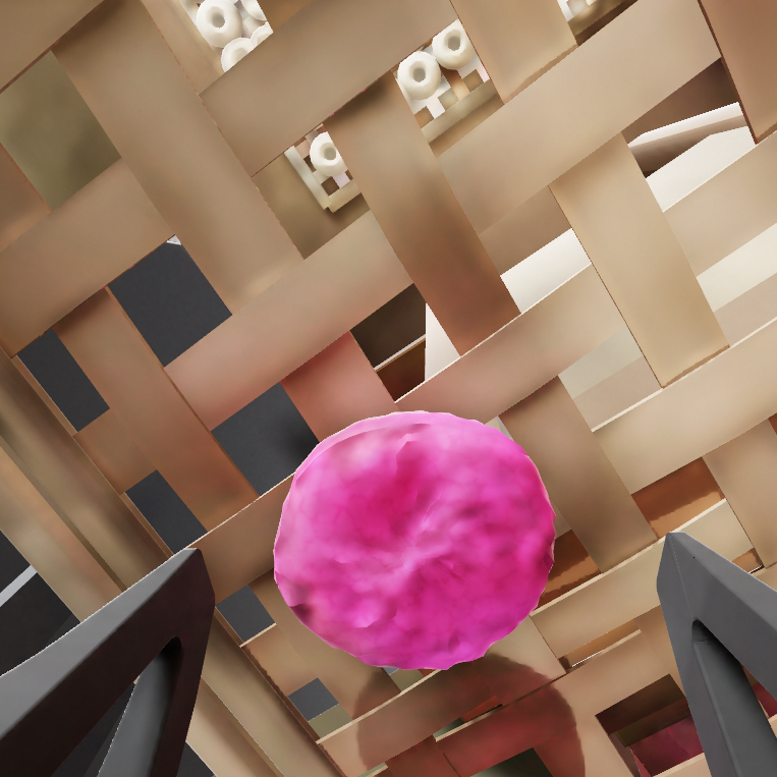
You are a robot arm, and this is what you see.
How far is the point at [355, 56] displaced sideways from the gripper fingers?
Left 1.5 centimetres.

The point at [355, 56] is how far from the camera?
~11.5 centimetres.

Is the separation between the point at [460, 379] and the tool tip below 10 centimetres? Return a boolean.
True

Which way, up or down in its own camera frame, should the end effector shift to point directly at the point at [355, 56]?
Up.

